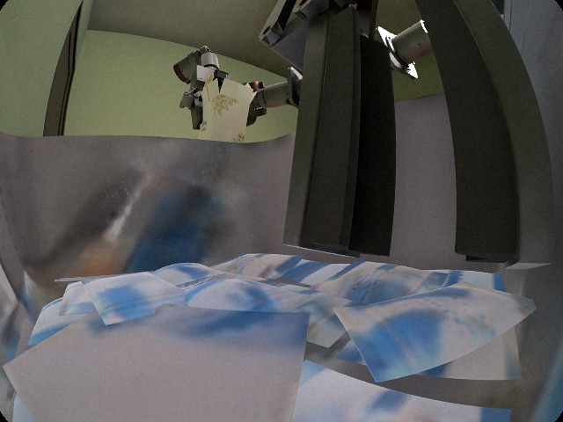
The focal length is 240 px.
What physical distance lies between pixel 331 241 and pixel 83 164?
3.65 inches

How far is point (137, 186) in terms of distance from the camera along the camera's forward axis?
0.084 m

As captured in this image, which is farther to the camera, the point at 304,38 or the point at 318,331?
the point at 304,38

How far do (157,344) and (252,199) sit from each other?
10.2 cm

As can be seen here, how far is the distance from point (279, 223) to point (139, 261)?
0.224 ft

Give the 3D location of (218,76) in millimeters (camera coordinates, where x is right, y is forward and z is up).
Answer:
(-119, 390, 253)

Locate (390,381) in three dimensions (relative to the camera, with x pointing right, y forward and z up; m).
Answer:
(0.017, 0.027, -0.026)

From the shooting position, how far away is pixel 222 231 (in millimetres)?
110

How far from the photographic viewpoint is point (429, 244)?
0.071 metres

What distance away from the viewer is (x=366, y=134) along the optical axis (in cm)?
4.8

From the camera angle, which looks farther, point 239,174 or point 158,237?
point 239,174

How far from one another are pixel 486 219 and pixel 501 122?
0.040 feet

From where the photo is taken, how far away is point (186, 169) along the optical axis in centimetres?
10.1

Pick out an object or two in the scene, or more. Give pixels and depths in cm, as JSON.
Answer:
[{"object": "white gift box", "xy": [234, 110], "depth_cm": 31.3}, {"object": "small striped packet", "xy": [269, 269], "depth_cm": 7.8}]

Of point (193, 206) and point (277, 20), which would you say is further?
point (193, 206)

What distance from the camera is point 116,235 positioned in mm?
75

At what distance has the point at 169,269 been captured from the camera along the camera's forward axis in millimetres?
67

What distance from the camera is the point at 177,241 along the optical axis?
9.3 centimetres
